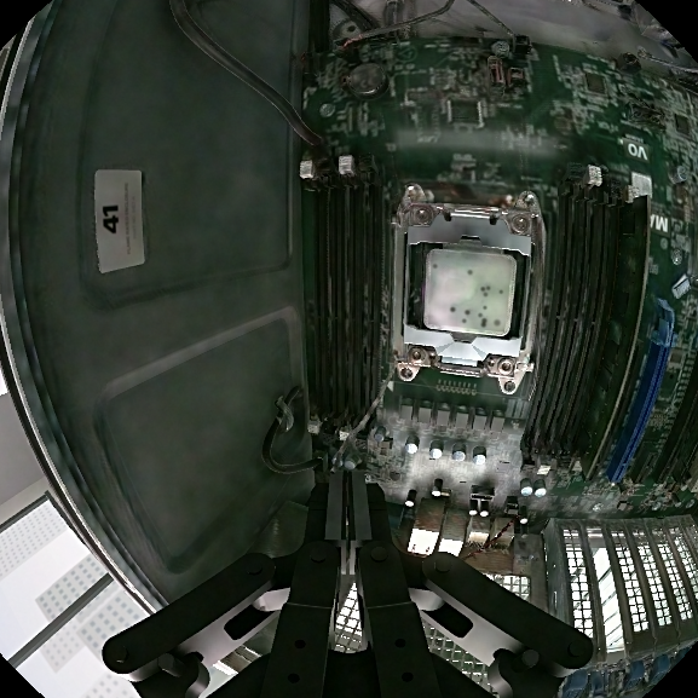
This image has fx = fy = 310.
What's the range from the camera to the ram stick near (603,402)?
around 11.6 cm
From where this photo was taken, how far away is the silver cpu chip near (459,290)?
around 13.9 cm
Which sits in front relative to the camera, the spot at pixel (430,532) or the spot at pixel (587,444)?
the spot at pixel (587,444)
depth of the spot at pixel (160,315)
around 9.0 cm
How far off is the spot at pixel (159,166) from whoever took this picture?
around 7.8 cm
